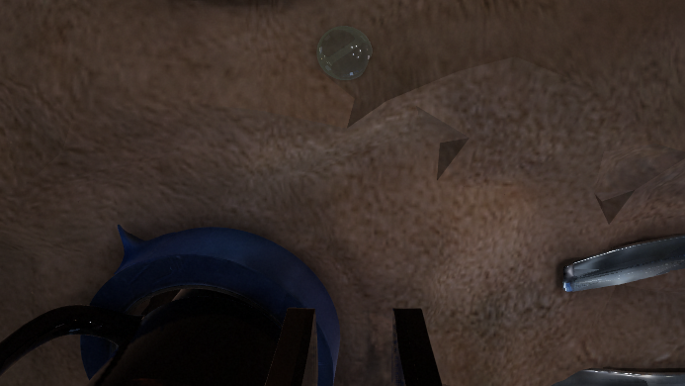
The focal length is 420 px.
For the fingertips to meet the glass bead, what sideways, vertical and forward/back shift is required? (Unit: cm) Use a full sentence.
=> The end effector reaches the glass bead with its fingertips after moving 0.6cm to the left, 6.8cm up and 6.6cm forward.
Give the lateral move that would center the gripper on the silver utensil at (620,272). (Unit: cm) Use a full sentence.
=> The lateral offset of the silver utensil at (620,272) from the gripper fingertips is 11.2cm to the right.
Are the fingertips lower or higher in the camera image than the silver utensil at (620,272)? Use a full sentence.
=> The fingertips are lower in the camera image.
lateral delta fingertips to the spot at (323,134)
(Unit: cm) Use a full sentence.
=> The lateral offset of the spot at (323,134) from the gripper fingertips is 1.2cm to the left.
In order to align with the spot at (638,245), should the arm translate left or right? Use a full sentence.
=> In this image, the spot at (638,245) sits on the gripper's right.
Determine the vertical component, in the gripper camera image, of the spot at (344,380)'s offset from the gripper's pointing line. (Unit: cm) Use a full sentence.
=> In the end effector's frame, the spot at (344,380)'s up/down displacement from the approach line is 8.9cm down.
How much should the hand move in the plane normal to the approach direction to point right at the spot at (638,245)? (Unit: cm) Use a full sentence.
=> The alignment correction needed for the spot at (638,245) in gripper coordinates is 11.8cm to the right and 1.1cm down.
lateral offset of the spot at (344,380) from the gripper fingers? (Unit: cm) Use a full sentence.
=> Laterally, the spot at (344,380) lies away from the gripper tips by 0.7cm to the left.
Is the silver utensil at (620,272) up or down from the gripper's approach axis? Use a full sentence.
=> In the end effector's frame, pointing straight at the silver utensil at (620,272) requires the gripper to move down.
